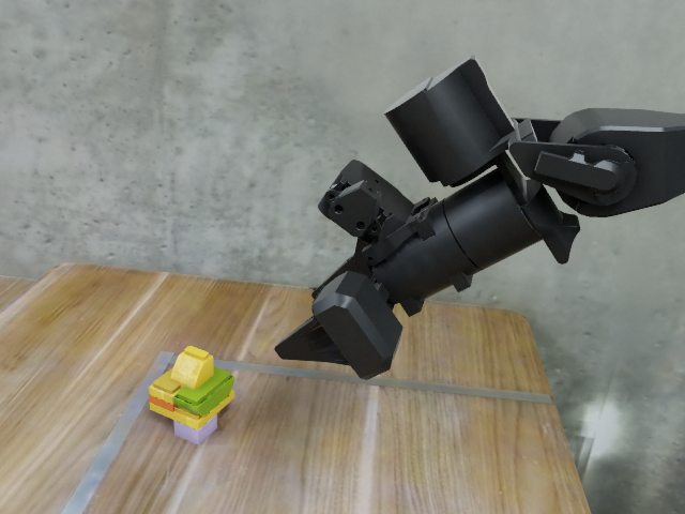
Query: what depth is the yellow brick near [197, 366] at
In mm, please. Just the number.
Result: 663
Query: what depth is the green brick near [209, 395] at
In mm, please. Just the number.
Result: 662
Query: what depth is the point at [655, 24] at
In mm, please. Just the number.
Result: 812
Query: what depth is the lilac brick near [203, 434] at
In mm, please. Just the number.
Result: 667
